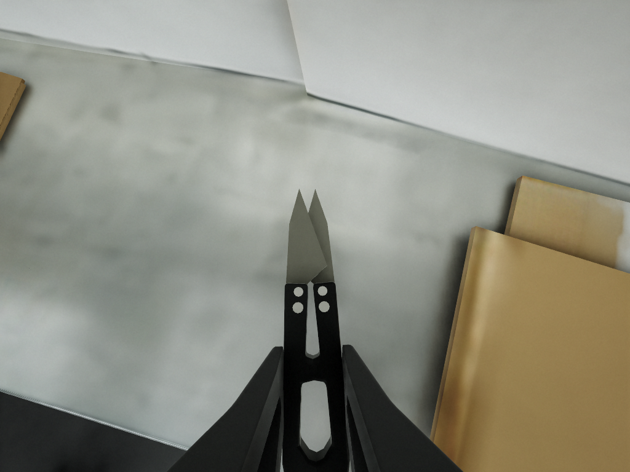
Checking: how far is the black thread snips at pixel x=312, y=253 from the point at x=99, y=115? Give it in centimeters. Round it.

18 centimeters.

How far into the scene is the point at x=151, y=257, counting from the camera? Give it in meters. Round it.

0.18 meters.

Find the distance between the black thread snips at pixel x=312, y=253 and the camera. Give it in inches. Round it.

4 inches.

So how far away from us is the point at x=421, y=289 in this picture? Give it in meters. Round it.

0.17 meters.

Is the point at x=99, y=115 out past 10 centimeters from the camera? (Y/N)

Y.

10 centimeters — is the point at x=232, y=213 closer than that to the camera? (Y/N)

N.

